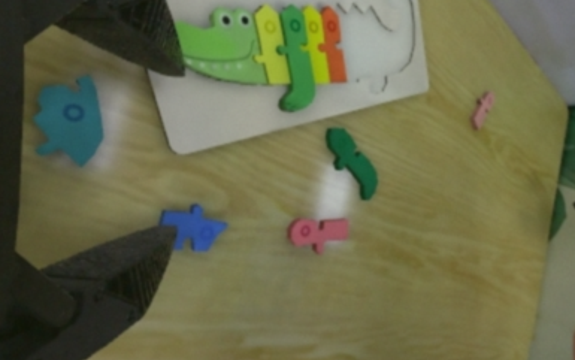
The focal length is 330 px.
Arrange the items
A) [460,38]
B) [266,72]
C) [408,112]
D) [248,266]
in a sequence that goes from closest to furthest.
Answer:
[266,72] → [248,266] → [408,112] → [460,38]

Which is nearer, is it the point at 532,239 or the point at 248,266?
the point at 248,266

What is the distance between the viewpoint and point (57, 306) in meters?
0.104

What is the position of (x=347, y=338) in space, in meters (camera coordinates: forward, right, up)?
(0.344, 0.062, -0.160)

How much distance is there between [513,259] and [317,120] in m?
0.475

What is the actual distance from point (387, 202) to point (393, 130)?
0.080 m

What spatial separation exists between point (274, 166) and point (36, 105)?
0.514 ft

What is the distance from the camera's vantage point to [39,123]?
19.0cm

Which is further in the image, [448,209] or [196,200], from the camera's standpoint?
[448,209]

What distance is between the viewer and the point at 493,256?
50.4 cm

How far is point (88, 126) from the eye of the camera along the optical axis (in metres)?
0.201

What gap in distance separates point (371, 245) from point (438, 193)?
5.12 inches

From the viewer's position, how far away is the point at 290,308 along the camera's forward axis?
302 millimetres

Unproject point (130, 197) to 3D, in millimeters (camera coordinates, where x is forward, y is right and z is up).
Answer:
(225, -100, -11)

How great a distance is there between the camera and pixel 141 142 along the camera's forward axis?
22.4cm

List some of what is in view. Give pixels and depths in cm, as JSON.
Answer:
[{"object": "wooden crocodile puzzle board", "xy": [380, 61], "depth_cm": 32.8}]

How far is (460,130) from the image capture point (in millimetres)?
425

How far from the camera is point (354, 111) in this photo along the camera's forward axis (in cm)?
32.0
